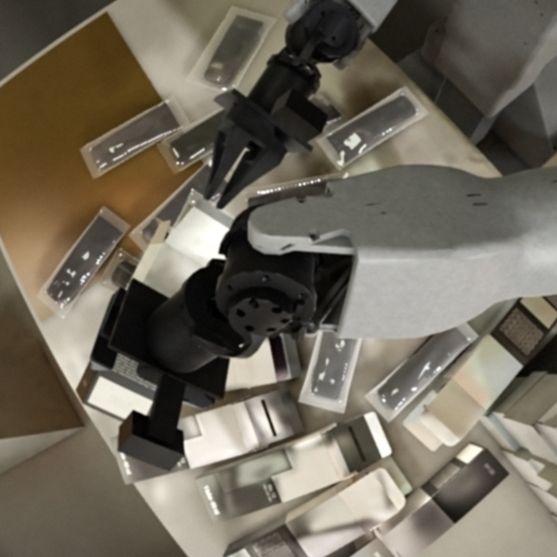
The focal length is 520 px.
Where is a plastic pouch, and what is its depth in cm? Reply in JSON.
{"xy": [327, 393], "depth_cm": 61.0}
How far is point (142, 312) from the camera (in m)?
0.381
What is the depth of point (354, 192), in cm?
32.3
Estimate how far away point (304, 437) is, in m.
0.602
